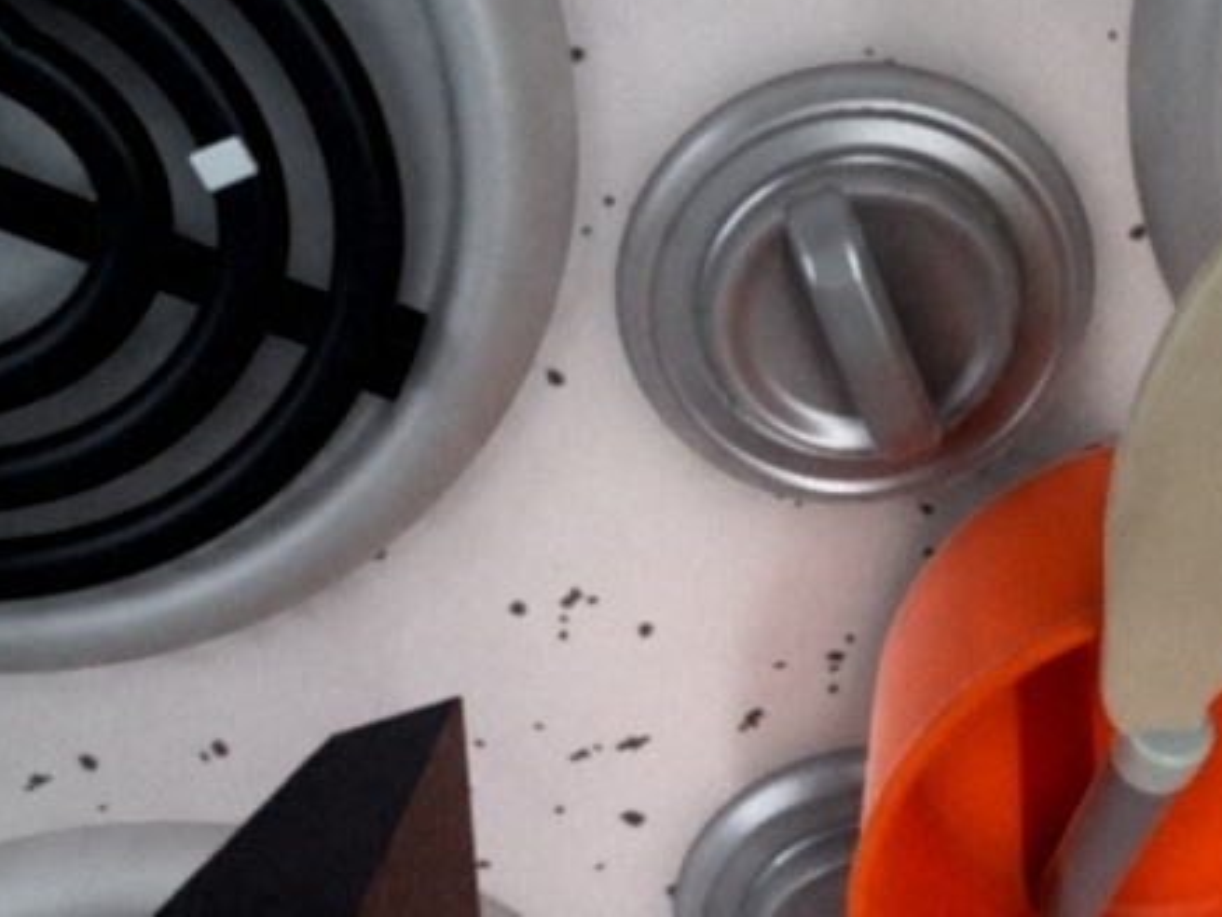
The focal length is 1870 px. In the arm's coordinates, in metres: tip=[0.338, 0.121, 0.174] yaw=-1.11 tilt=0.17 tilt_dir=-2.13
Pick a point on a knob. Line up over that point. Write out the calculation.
Knob: pixel (907, 199)
Going straight down, the gripper lands at: (814, 299)
Error right in the picture ≈ 0.010 m
Error up in the picture ≈ 0.009 m
Picture right, in the arm's axes = (cos(yaw), sin(yaw)) = (cos(-1.11), sin(-1.11)) = (0.445, -0.896)
Picture up, in the arm's axes = (-sin(yaw), cos(yaw)) = (0.896, 0.445)
Move = error right · picture right + error up · picture up = 0.010 · (0.445, -0.896) + 0.009 · (0.896, 0.445) = (0.013, -0.005) m
Goal = tip + move = (0.338, 0.121) + (0.013, -0.005) = (0.351, 0.116) m
Distance to move = √(0.013² + (-0.005)²) = 0.014 m
Lined up before the move (within 0.02 m)? 0.014 < 0.02, so yes
